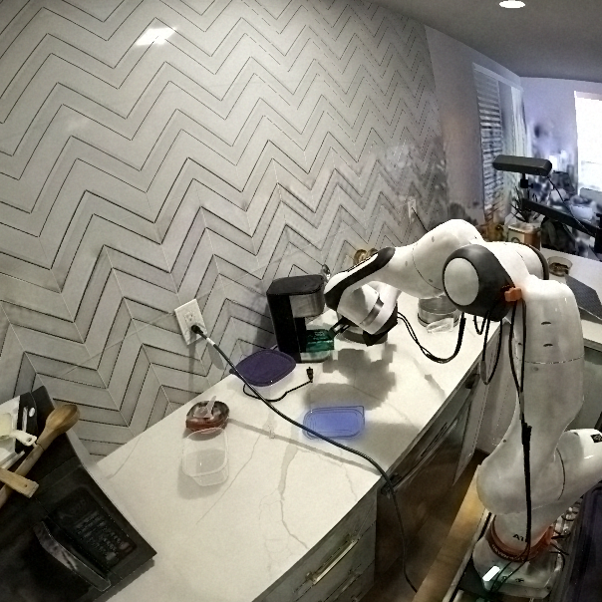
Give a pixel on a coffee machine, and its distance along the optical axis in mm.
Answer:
(304, 289), 1081 mm

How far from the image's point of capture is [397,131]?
1.61 meters

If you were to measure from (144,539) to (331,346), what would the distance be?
2.568 ft

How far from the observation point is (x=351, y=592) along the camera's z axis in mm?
924

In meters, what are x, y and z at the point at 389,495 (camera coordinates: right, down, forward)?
(0.224, 0.468, 0.783)

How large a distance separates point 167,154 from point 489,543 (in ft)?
3.90

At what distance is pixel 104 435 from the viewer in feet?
2.90

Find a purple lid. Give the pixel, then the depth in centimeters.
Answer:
(257, 365), 111.8 centimeters

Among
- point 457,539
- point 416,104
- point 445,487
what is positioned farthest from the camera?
point 416,104

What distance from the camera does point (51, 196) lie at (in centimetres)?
69.3

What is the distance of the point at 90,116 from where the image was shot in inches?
28.06

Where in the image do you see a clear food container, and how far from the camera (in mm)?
(198, 447), 863 mm

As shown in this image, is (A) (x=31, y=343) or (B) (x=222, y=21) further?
(B) (x=222, y=21)

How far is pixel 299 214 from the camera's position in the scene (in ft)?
4.17

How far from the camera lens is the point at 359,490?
2.315ft

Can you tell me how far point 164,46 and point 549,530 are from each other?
1.46 metres

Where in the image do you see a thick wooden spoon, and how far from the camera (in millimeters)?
(56, 426), 533 millimeters

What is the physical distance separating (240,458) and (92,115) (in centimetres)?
94.3

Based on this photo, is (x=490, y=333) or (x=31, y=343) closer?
(x=31, y=343)

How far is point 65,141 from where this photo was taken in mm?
685

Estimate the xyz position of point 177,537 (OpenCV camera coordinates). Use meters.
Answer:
(-0.267, 0.509, 0.640)
